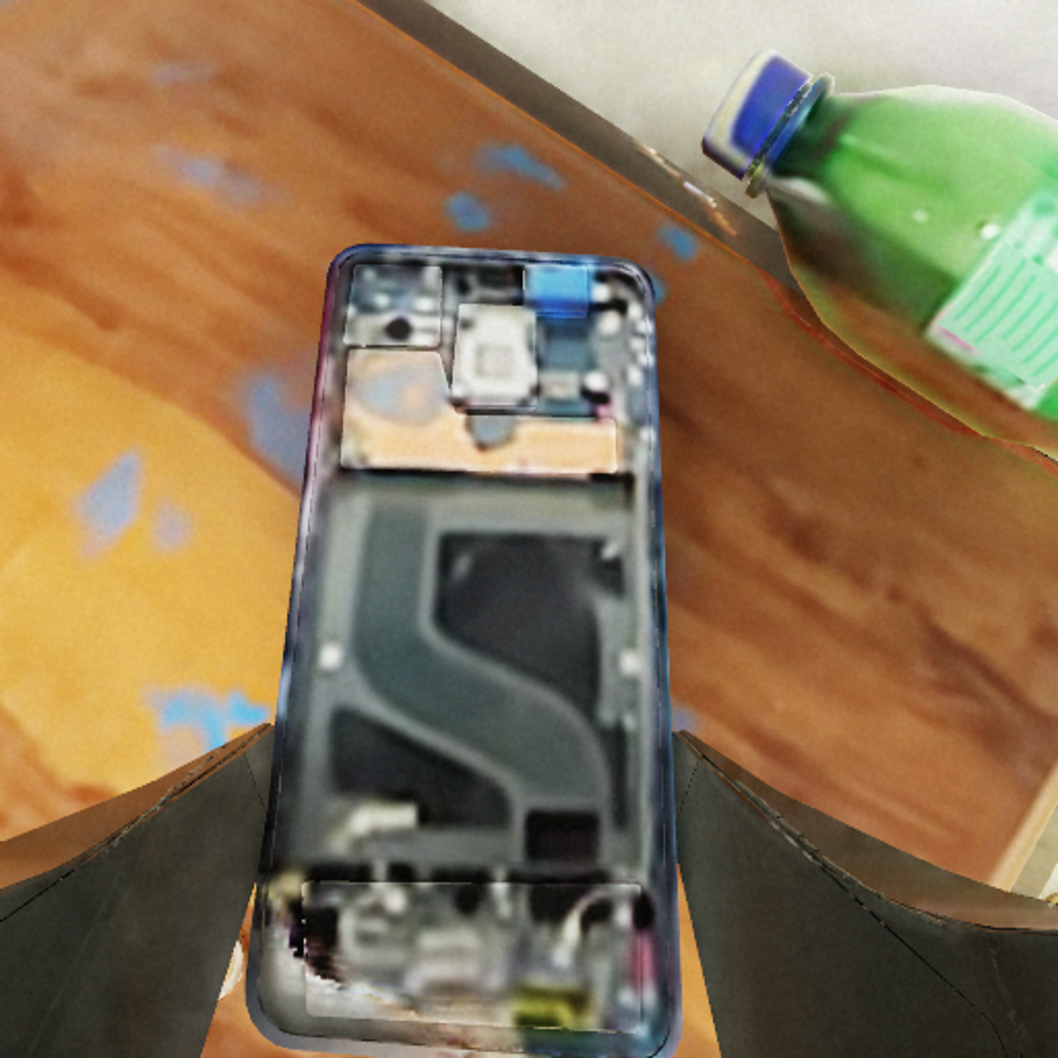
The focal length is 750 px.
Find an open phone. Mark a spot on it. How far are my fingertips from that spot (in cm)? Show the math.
Where the fingertips would meet: at (475, 719), depth ≈ 14.0 cm
Open phone: at (523, 759), depth ≈ 13.9 cm
Ahead = object depth − fingertip depth = 13.9 − 14.0 = -0.1 cm
Right of the fingertips ≈ 0.9 cm
Down from the fingertips ≈ 0.7 cm
Distance = √(ahead² + right² + down²) = √((-0.1)² + 0.9² + 0.7²) = 1.1 cm
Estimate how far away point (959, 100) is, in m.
0.168
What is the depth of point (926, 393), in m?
0.196
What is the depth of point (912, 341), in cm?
18.1
